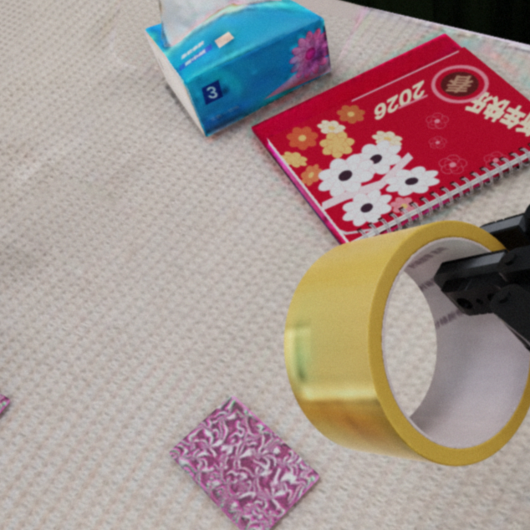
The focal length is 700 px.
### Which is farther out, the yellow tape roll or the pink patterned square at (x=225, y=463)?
the pink patterned square

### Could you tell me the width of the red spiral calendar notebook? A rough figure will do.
21 cm

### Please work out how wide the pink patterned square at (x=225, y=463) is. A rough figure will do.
6 cm

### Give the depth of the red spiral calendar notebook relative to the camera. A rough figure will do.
60 cm

